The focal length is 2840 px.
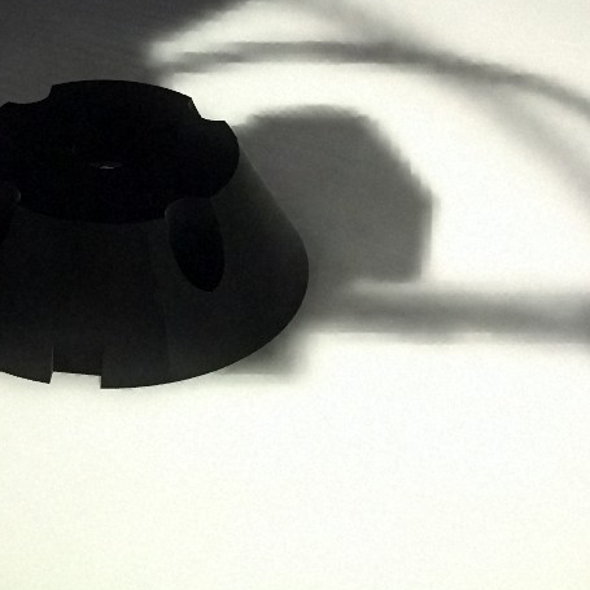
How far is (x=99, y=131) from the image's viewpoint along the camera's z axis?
0.502m

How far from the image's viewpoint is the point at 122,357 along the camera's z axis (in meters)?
0.481

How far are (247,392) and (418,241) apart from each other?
0.056m

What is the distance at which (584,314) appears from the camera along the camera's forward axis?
506 mm

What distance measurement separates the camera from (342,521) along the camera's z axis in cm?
45.7

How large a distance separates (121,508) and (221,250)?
56mm

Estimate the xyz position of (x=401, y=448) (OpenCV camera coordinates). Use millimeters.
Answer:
(18, 25, 473)

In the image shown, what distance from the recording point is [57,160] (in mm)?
493

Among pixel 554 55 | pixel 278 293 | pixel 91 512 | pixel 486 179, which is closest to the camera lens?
pixel 91 512

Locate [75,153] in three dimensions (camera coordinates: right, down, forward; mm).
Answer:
(-39, -25, 500)

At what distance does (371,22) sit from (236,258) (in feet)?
0.366

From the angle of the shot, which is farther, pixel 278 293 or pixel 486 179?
pixel 486 179

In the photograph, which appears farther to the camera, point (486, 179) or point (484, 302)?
point (486, 179)

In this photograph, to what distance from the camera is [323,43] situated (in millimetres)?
578

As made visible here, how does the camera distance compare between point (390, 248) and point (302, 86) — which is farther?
point (302, 86)

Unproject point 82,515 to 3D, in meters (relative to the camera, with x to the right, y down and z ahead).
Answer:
(-0.034, 0.035, 0.454)

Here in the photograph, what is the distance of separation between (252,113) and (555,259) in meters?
0.072

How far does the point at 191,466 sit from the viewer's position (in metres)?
0.466

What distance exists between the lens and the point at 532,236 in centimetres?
52.5

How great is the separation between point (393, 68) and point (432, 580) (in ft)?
0.508

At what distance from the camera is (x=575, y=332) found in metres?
0.502

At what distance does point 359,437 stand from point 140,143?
0.068 meters

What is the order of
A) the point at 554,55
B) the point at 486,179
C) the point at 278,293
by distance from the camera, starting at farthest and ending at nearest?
the point at 554,55 > the point at 486,179 > the point at 278,293
